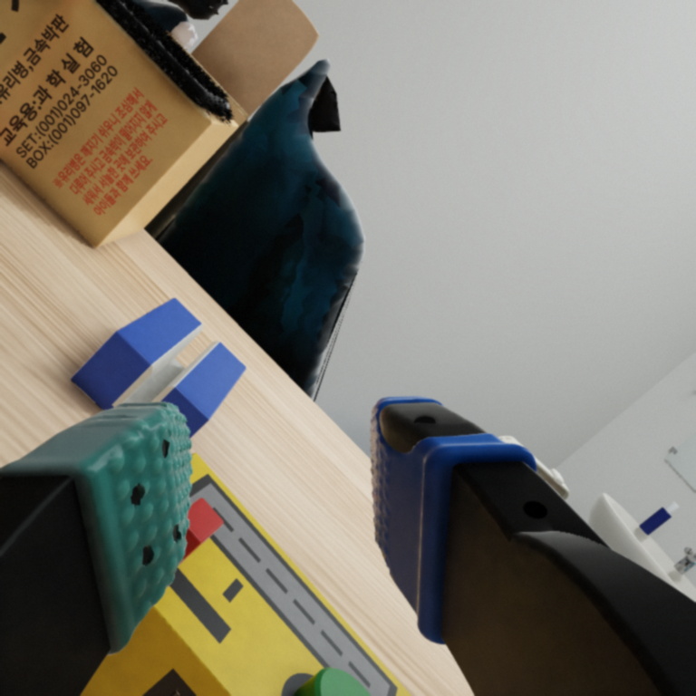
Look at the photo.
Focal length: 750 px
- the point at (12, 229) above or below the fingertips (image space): above
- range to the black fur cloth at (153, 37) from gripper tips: 13.4 inches
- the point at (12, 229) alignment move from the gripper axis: 5.6 inches left, 1.9 inches down
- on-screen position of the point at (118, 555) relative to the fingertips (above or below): below
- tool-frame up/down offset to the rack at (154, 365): 3.1 inches down
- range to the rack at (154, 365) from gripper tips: 7.7 inches
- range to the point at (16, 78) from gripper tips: 14.5 inches
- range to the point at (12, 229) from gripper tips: 11.8 inches
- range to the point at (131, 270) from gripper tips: 14.1 inches
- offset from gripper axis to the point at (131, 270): 4.2 inches left, 3.8 inches down
